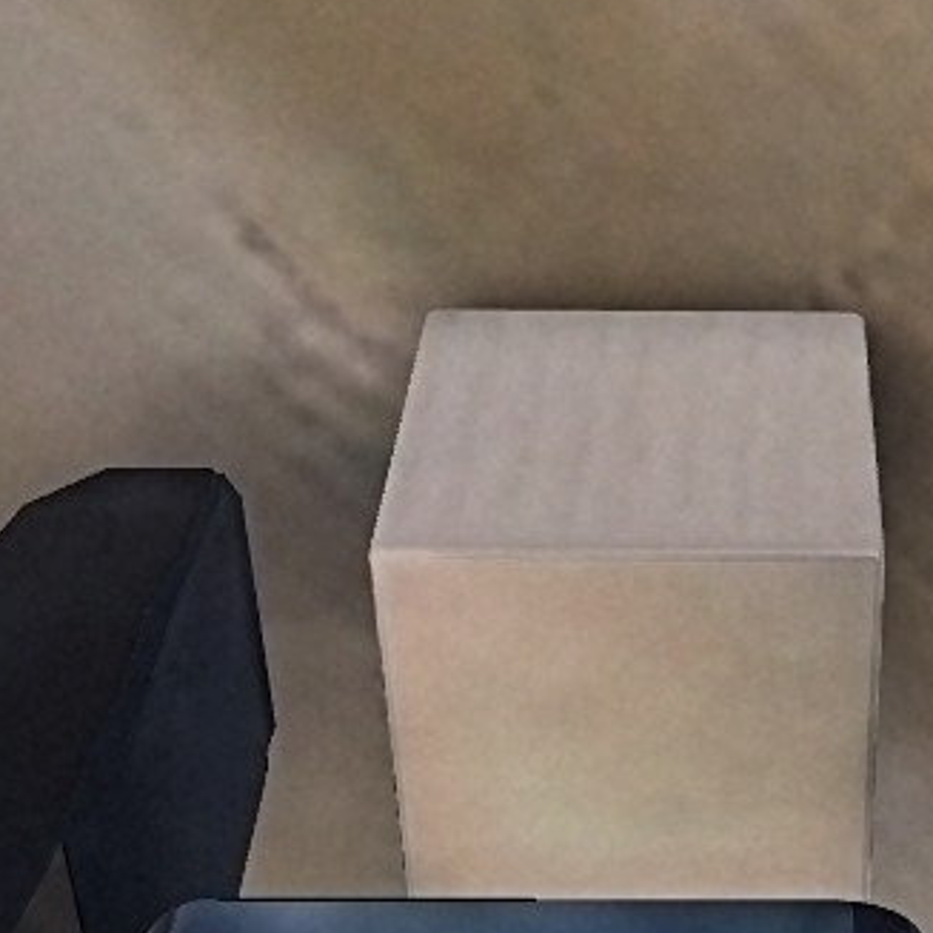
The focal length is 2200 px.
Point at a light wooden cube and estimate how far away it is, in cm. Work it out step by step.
Pixel: (643, 726)
Endpoints: (374, 603), (881, 606)
Apparent span = sqrt((881 - 374)**2 + (606 - 603)**2) = 507 px
Physical span ~ 3.0 cm
Distance from the camera = focal length * physical span / apparent span = 2200 * 3.0 / 507 = 13.0 cm
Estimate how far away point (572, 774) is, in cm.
13.7
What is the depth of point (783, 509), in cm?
13.2
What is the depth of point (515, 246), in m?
0.150
